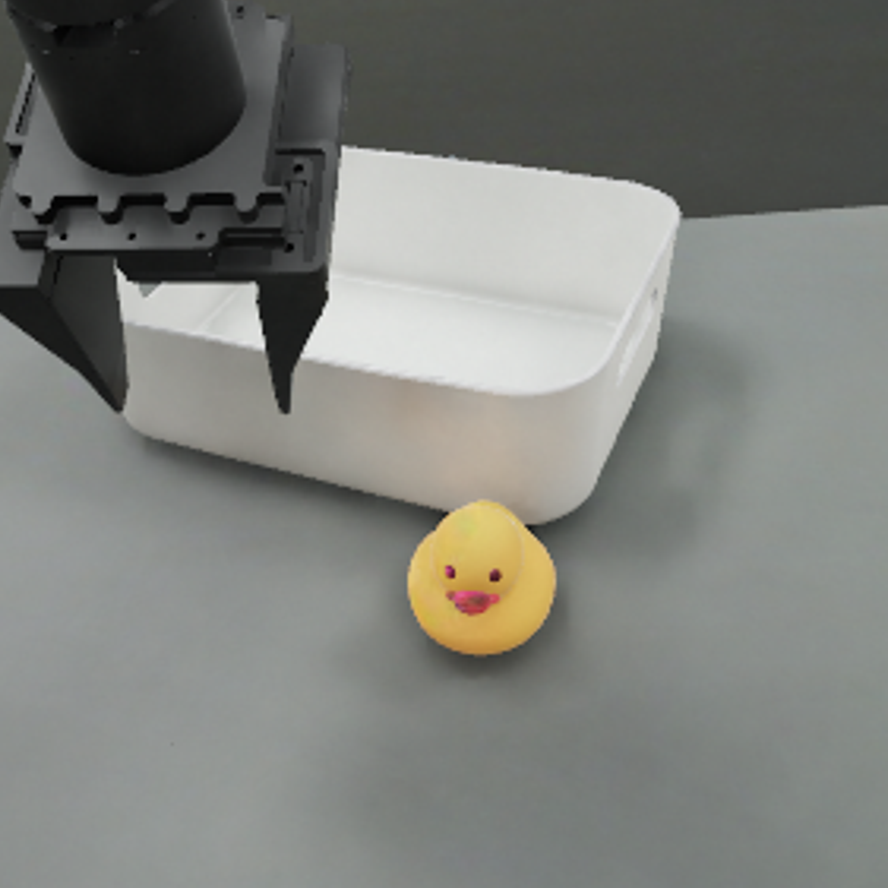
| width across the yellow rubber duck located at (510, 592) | 0.061 metres |
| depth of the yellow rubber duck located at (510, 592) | 0.488 metres |
